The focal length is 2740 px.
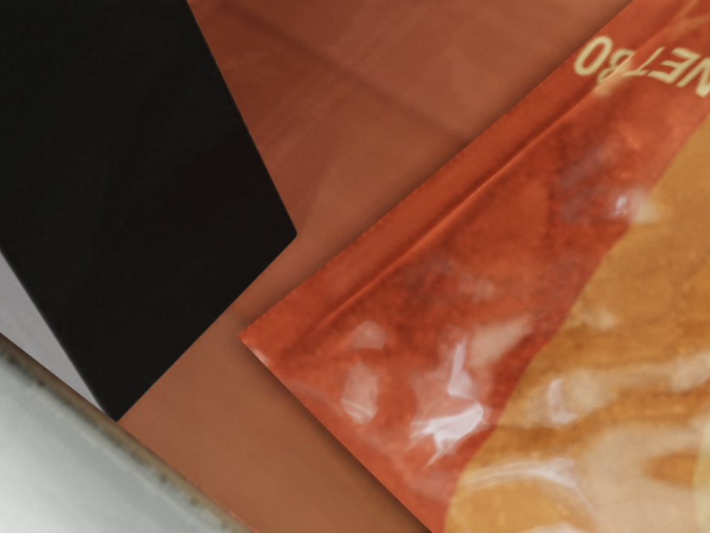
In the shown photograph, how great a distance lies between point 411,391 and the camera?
0.464 meters

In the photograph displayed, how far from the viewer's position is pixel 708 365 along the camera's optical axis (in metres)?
0.445

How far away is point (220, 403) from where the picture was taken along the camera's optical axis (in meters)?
0.499

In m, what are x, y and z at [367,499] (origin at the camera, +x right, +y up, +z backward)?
(0.002, -0.041, -0.480)

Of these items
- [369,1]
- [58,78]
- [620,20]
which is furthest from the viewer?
[369,1]

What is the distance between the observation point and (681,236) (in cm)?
46.0

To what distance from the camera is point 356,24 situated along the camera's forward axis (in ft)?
1.773

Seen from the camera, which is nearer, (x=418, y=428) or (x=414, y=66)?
(x=418, y=428)

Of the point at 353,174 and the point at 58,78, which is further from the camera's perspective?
the point at 353,174

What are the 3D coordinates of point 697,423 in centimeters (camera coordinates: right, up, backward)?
(5.5, -2.5, -44.0)

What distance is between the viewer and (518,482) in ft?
1.459

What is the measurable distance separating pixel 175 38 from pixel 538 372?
82mm

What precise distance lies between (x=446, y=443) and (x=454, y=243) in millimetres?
39

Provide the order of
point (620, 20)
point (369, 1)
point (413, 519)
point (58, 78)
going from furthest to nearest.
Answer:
point (369, 1) → point (620, 20) → point (413, 519) → point (58, 78)

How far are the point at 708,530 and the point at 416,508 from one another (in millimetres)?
53

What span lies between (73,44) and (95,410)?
105mm

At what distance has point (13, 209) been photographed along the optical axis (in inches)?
17.73

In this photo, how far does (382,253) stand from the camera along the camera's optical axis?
49.3 cm

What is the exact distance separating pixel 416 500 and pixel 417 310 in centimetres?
3.4

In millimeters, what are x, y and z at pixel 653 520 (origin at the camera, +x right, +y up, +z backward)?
(47, -40, -435)

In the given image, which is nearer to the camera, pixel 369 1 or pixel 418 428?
pixel 418 428

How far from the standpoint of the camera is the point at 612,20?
0.509 metres

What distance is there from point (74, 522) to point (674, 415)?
0.132m
